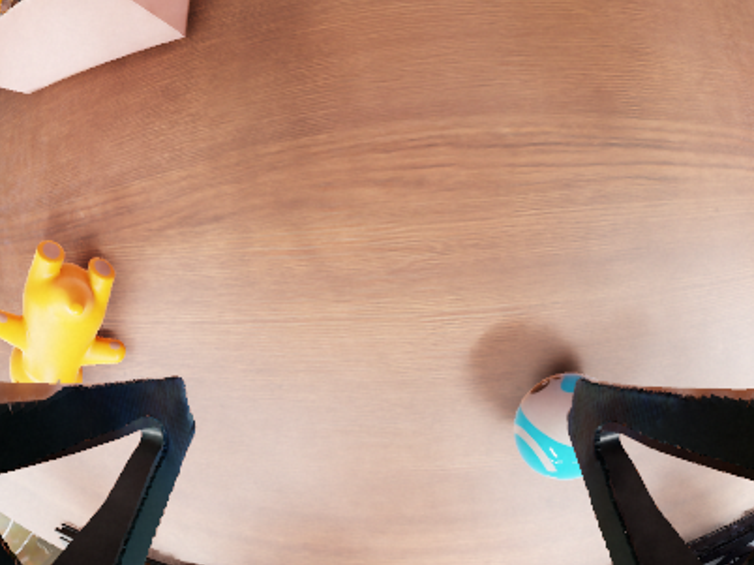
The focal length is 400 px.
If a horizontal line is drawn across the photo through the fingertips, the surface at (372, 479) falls below it.
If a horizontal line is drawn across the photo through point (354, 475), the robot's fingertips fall above it.
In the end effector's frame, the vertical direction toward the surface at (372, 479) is down.
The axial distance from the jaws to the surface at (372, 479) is 12.6 centimetres.
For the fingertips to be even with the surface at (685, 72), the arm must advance 12.6 centimetres.
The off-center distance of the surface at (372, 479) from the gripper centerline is 0.9 centimetres to the left.
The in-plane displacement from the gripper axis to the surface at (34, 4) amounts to 18.4 centimetres to the left and 15.4 centimetres up.
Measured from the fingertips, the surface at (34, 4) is 24.9 centimetres away.
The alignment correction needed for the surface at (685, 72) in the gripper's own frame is 19.0 centimetres to the right and 12.7 centimetres up.
